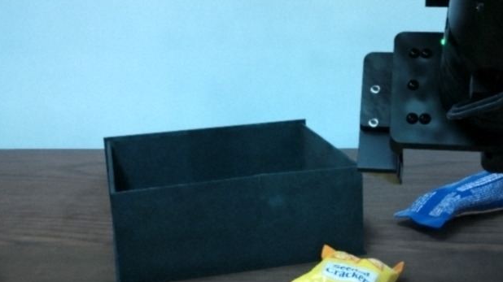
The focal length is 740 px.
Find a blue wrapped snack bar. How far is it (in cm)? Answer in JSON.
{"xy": [430, 207], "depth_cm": 65.8}
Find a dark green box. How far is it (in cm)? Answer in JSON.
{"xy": [208, 204], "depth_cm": 56.8}
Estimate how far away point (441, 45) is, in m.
0.376
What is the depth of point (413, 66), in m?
0.371
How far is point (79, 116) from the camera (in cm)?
103.3
